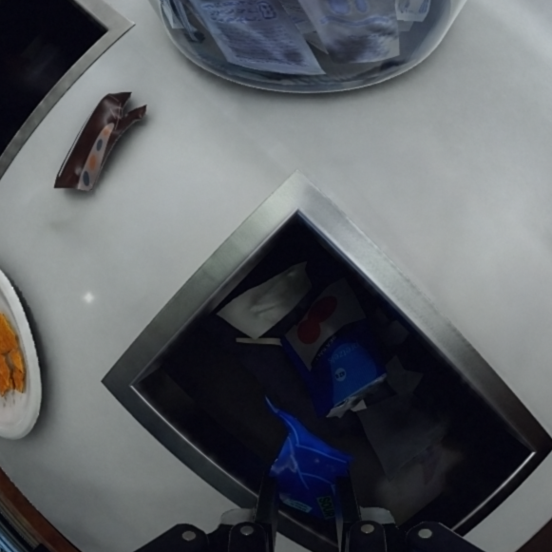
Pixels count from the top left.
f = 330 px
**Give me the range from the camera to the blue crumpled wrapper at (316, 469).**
12.4 centimetres

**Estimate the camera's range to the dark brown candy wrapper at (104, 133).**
17.9 centimetres

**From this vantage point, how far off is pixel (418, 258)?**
18.1 centimetres

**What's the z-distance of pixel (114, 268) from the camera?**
19.5 centimetres

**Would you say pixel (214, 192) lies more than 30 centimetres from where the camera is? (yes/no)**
No

